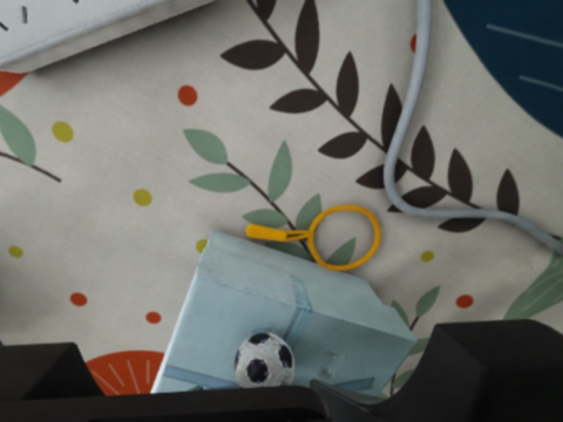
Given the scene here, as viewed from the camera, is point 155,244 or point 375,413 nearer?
point 375,413

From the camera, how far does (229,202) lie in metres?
0.213

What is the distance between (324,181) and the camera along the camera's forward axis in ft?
0.715

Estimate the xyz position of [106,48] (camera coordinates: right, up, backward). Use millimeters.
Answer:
(-114, 105, -167)

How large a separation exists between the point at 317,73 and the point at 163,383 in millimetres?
232

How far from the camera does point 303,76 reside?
0.623 feet

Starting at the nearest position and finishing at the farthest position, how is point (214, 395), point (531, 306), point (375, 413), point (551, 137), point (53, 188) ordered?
1. point (214, 395)
2. point (375, 413)
3. point (53, 188)
4. point (551, 137)
5. point (531, 306)

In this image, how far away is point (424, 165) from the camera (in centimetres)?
22.5

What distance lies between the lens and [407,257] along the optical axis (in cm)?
25.2

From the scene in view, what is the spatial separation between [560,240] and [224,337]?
28.5cm

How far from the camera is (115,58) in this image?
0.169 metres

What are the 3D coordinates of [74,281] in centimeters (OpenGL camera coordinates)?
(-17.8, -6.1, -21.9)

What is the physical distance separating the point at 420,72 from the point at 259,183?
0.125 meters

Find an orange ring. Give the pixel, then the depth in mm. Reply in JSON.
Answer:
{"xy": [256, 231], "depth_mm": 219}

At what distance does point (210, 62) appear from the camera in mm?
179

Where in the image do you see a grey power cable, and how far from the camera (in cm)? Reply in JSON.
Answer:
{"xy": [420, 74], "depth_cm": 17.9}

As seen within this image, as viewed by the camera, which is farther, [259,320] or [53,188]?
[53,188]

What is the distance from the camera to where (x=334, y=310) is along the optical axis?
0.178 metres
